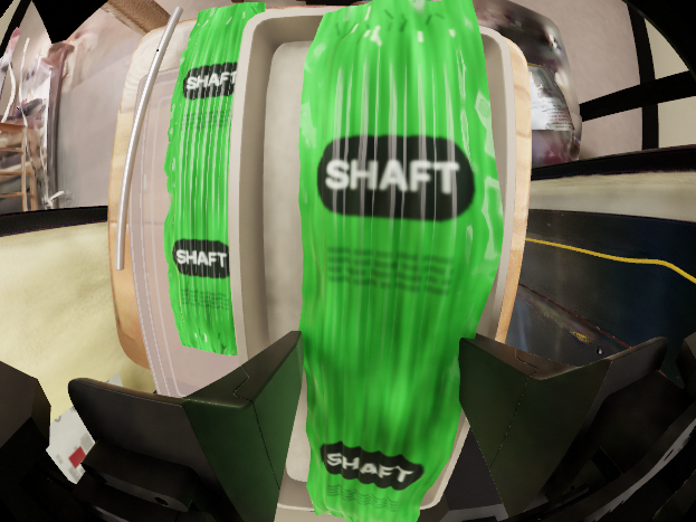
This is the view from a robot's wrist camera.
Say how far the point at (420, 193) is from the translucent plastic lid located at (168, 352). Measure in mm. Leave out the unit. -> 218
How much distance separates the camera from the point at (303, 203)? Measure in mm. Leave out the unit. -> 96
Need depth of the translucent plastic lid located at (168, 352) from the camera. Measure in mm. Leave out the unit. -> 192
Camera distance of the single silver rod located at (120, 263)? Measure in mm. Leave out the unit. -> 170
